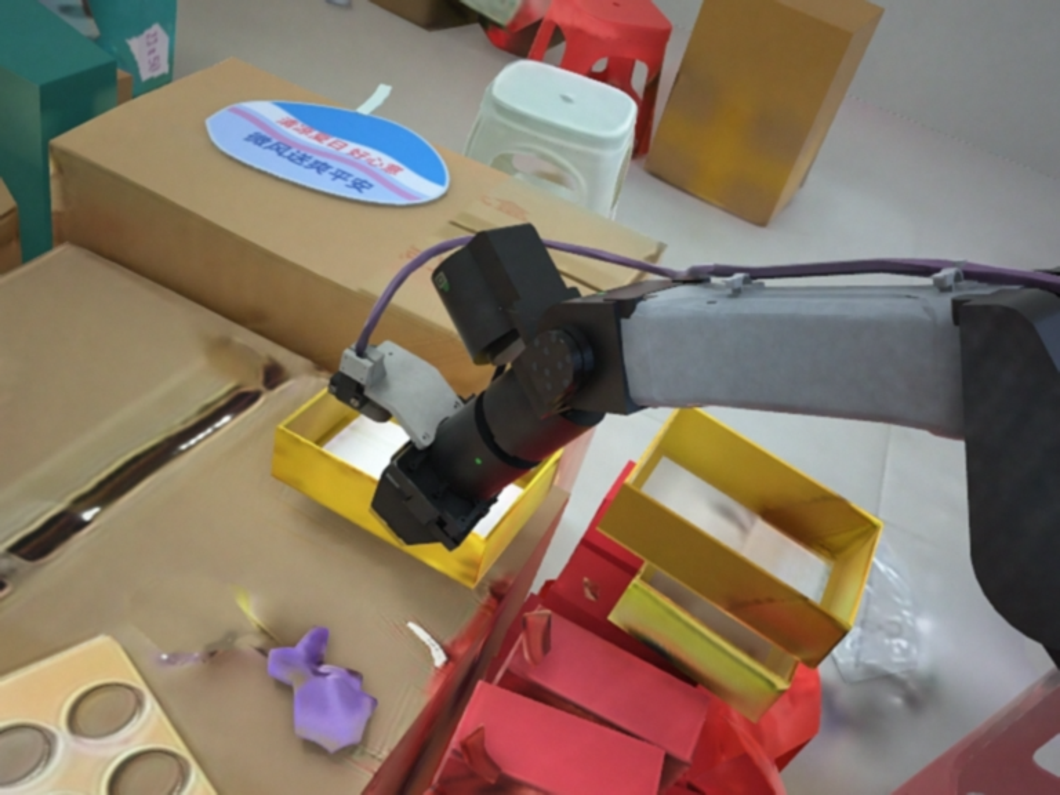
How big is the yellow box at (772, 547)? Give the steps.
Real size ≈ 18.9 cm
Edge pixels: (639, 460), (859, 604)
Apparent size = √((859 − 639)² + (604 − 460)²) = 263 px
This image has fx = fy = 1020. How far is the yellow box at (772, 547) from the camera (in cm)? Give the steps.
Depth = focal length × real size ÷ apparent size = 1020 × 18.9 ÷ 263 = 73.3 cm
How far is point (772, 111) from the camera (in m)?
2.04
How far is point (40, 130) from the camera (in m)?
1.19
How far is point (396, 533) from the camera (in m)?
0.68
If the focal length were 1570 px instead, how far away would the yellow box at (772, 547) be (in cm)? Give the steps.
Depth = focal length × real size ÷ apparent size = 1570 × 18.9 ÷ 263 = 112.8 cm
